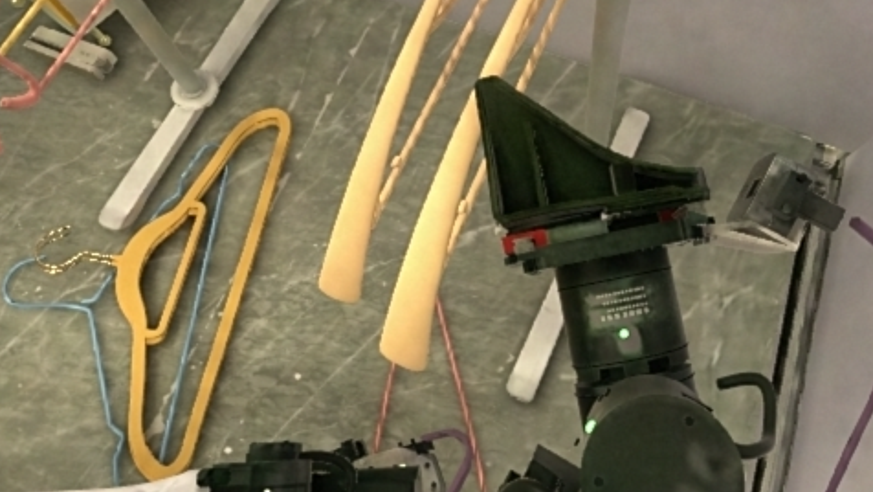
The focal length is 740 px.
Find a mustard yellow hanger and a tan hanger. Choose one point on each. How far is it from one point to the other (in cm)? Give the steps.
Mustard yellow hanger: at (129, 278), depth ≈ 80.6 cm
Tan hanger: at (431, 250), depth ≈ 38.5 cm
Difference in the image plane ≈ 40.4 cm
Depth difference = 80.6 − 38.5 = 42.1 cm
Distance = √(difference in the image plane² + depth difference²) = √(40.4² + 42.1²) = 58.3 cm
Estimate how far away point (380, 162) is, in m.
0.433
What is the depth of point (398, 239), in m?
0.862
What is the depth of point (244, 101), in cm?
92.5
